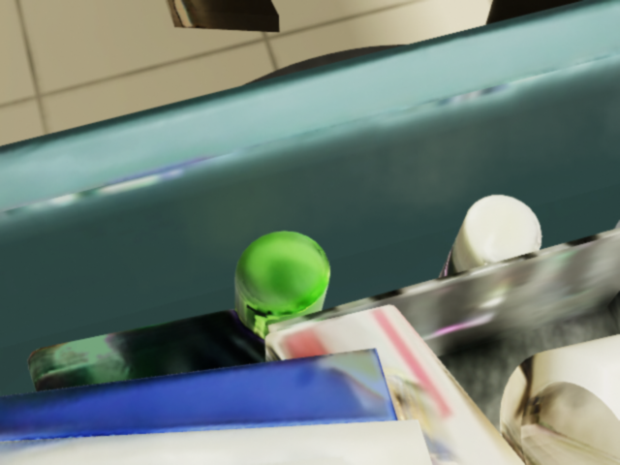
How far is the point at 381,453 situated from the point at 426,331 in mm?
70

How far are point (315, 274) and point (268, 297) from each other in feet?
0.043

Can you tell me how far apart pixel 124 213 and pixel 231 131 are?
0.122 feet

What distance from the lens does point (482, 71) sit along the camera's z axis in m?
0.257

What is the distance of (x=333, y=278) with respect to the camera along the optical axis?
1.092 ft

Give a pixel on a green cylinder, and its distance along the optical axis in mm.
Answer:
(288, 267), 258 mm

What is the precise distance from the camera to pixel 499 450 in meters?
0.233

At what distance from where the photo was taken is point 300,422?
22.7 centimetres

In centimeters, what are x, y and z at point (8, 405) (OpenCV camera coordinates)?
(-7.0, 4.0, 23.4)

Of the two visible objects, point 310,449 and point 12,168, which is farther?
point 12,168

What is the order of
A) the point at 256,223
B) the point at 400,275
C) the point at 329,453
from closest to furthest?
1. the point at 329,453
2. the point at 256,223
3. the point at 400,275

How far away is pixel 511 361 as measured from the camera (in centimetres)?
31.3

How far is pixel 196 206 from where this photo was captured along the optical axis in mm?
272

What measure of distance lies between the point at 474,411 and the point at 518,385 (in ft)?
0.106

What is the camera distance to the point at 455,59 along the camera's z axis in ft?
0.849

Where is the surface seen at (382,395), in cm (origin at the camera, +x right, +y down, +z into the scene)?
(1.6, 3.7, 22.7)

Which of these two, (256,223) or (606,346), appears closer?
(606,346)

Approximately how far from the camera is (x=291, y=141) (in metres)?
0.253
